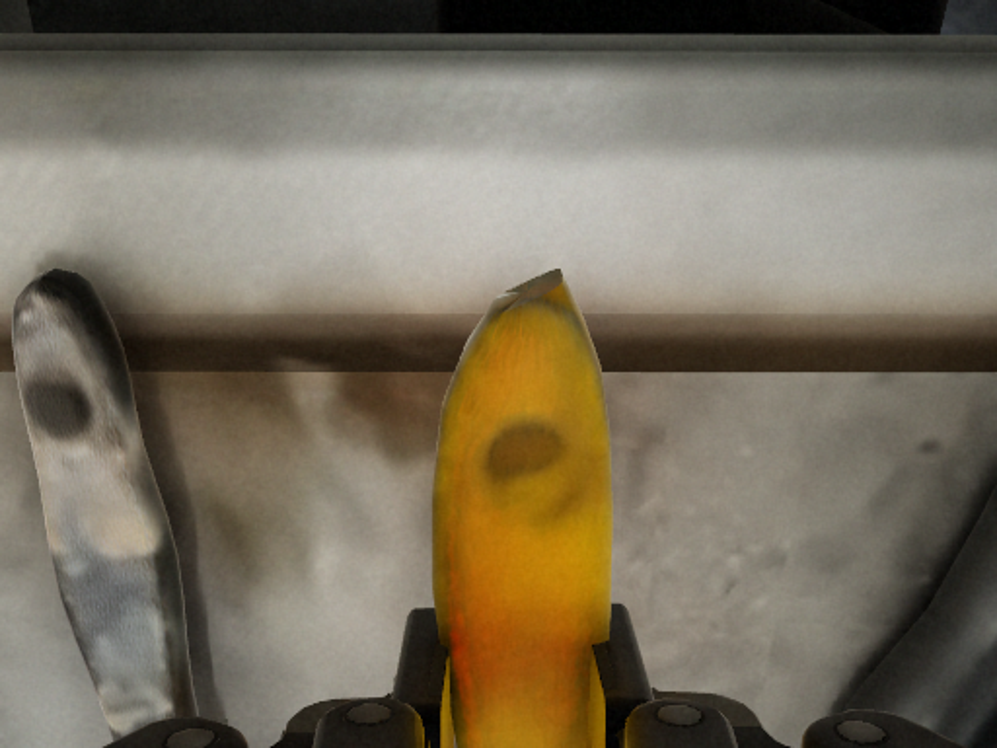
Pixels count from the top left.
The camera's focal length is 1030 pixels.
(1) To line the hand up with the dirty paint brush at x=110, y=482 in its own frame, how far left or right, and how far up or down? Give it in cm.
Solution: left by 6.5 centimeters, up by 2.8 centimeters
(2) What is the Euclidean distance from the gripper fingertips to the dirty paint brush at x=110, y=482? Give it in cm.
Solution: 7.1 centimeters
